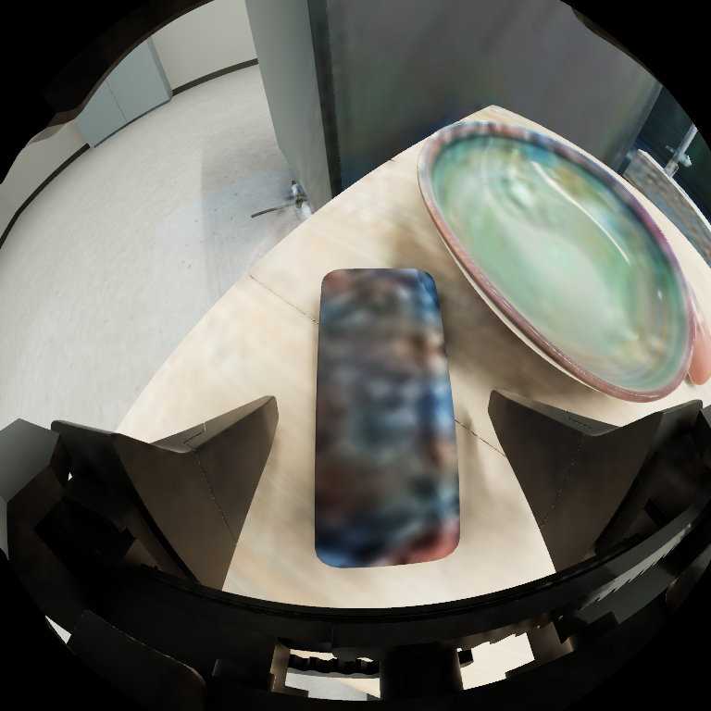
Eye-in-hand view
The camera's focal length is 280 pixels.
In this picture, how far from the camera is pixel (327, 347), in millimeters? Estimated at 112 mm.
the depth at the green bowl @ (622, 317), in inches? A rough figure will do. The depth is 5 in.
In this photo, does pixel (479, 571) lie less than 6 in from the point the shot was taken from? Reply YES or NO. YES.
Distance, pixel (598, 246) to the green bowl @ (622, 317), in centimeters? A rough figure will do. roughly 6 cm
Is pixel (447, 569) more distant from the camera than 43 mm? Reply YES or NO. YES.
